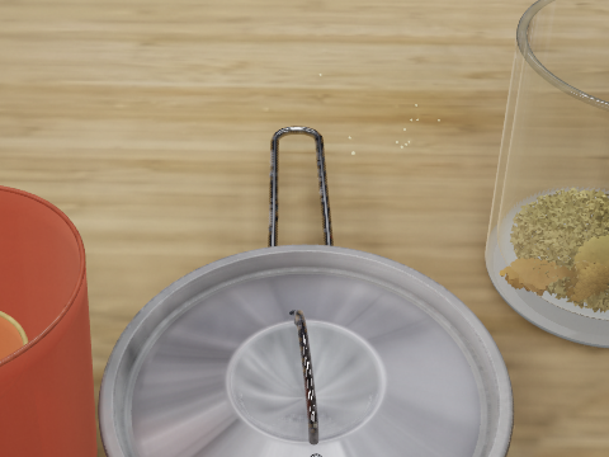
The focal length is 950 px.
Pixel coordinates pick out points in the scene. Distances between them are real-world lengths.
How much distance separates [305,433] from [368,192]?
5.86 inches

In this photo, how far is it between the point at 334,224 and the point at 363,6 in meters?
0.184

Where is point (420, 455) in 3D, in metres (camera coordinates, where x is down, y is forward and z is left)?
(0.063, 0.266, -0.032)

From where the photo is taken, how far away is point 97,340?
0.332 metres

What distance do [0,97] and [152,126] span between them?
78 millimetres

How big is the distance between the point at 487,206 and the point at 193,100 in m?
0.148

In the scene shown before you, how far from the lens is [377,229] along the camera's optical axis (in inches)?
14.91

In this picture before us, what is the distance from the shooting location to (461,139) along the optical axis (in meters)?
0.426

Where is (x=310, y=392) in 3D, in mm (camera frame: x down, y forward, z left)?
(45, 262, -2)

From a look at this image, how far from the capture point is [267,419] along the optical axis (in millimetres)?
274

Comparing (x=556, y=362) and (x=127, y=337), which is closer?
(x=127, y=337)

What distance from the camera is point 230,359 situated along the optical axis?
0.285 metres

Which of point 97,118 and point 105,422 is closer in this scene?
point 105,422

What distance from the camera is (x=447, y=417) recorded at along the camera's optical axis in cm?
27.7

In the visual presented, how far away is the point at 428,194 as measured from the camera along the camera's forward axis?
396 mm

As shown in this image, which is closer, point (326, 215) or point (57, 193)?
point (326, 215)

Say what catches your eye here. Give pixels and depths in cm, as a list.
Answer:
- silver pan (273, 236): 34.0 cm

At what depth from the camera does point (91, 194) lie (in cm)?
39.3
